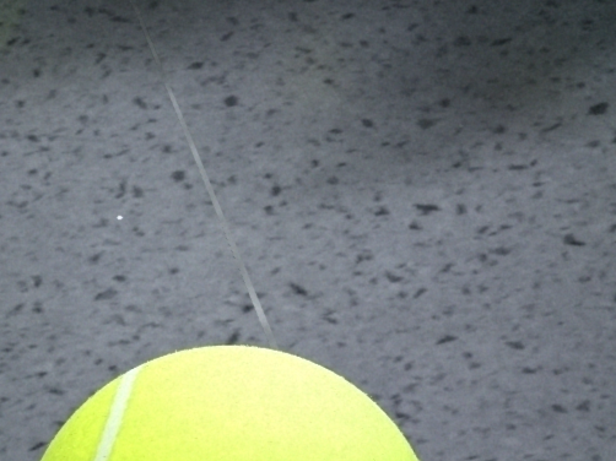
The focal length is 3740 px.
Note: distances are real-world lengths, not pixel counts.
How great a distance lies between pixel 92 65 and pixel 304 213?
0.193 ft

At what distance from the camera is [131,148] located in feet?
2.317

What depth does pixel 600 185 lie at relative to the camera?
2.278 ft

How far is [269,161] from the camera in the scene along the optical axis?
2.304 ft

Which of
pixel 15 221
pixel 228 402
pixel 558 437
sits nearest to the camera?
pixel 228 402

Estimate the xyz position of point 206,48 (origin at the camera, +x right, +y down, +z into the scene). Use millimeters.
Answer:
(-20, -35, 725)

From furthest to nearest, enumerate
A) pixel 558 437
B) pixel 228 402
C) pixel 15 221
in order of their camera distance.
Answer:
pixel 15 221 > pixel 558 437 > pixel 228 402

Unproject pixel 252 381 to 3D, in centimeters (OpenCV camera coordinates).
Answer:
(-0.9, 2.3, 57.4)

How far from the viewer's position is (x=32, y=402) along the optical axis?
0.662 meters

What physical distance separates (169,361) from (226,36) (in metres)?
0.155

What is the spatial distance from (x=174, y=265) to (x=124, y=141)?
0.035 meters

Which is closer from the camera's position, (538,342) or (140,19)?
(538,342)

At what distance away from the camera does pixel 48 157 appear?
70.5cm

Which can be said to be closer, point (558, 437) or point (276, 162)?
point (558, 437)

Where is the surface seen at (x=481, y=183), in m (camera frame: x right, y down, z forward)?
(0.032, -0.009, 0.696)

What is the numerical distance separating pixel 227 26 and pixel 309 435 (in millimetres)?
177

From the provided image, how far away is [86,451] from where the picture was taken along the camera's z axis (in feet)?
1.879

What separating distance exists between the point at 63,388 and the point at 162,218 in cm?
4.5

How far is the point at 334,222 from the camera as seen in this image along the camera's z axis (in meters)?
0.690

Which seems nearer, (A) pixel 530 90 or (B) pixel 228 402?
(B) pixel 228 402

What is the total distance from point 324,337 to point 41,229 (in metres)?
0.060

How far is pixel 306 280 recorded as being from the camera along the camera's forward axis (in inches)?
26.78

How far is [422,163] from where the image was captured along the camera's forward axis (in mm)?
700
